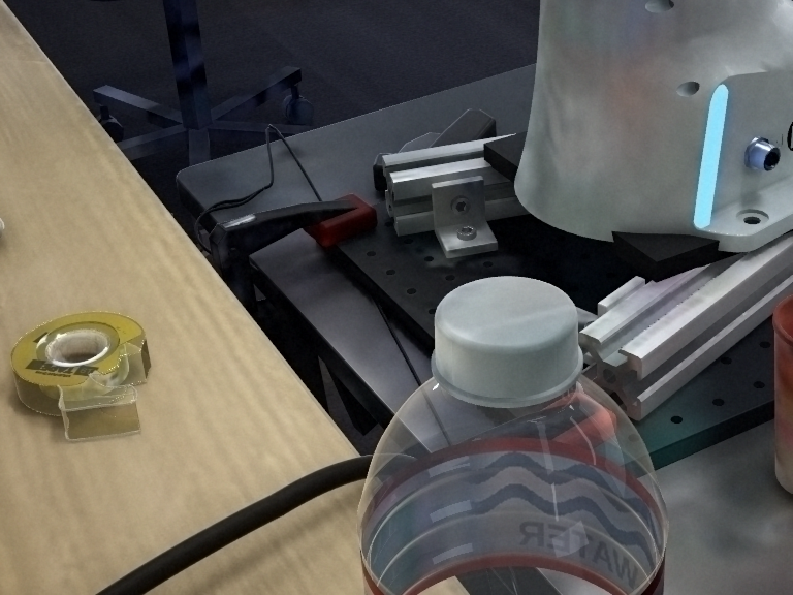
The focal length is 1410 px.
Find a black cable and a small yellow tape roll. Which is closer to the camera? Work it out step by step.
Black cable: at (310, 489), depth ≈ 48.9 cm
Small yellow tape roll: at (110, 343), depth ≈ 58.8 cm
Comparison: 48.9 < 58.8
Answer: black cable
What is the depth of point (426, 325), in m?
0.78
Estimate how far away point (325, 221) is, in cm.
85.4
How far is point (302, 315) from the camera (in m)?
0.82
